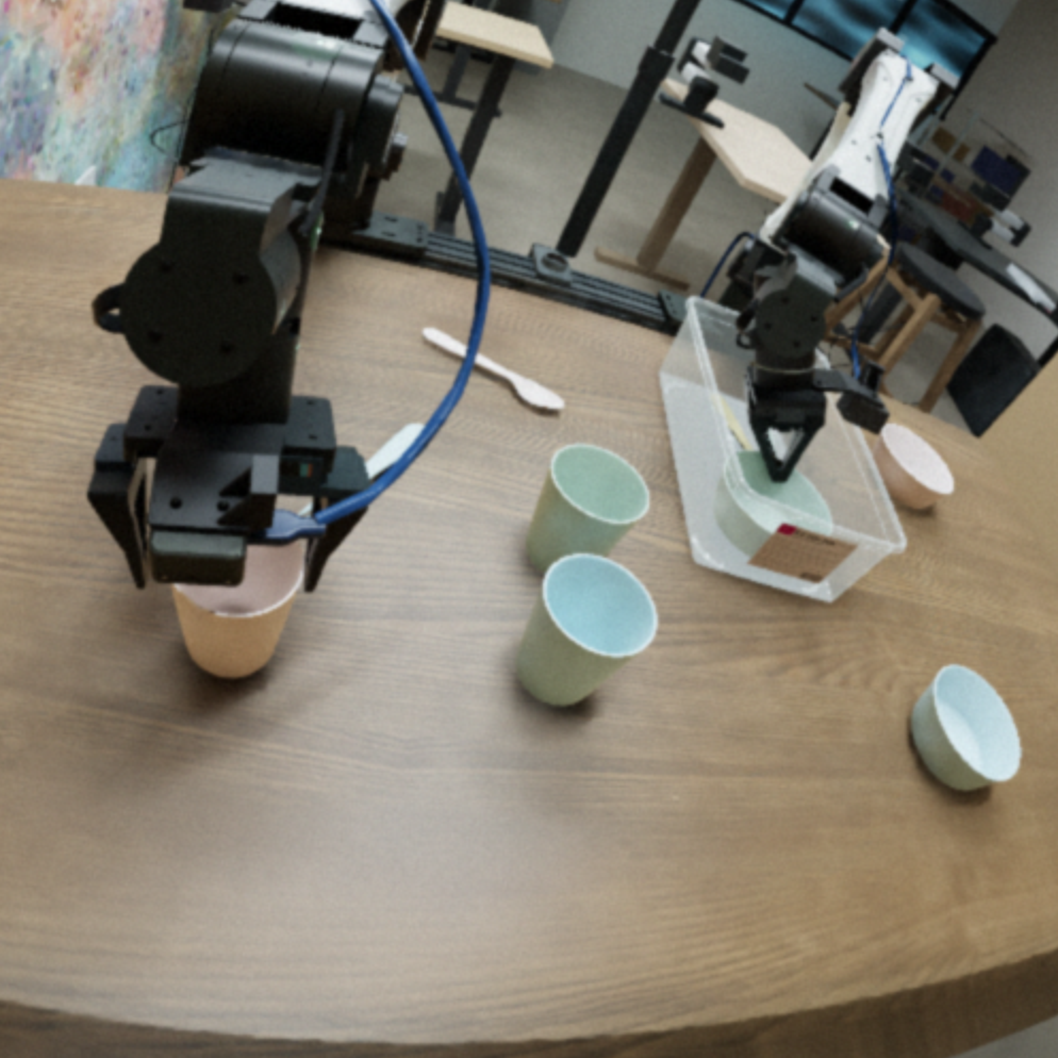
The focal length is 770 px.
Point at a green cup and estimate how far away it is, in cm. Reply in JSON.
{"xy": [573, 507], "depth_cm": 51.1}
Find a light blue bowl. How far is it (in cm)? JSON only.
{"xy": [980, 735], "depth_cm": 65.0}
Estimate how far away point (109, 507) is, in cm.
32.0
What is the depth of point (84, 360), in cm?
53.6
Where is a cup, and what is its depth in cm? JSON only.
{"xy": [580, 648], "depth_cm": 44.2}
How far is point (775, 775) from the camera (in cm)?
54.7
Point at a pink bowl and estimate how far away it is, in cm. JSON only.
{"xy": [899, 454], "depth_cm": 92.3}
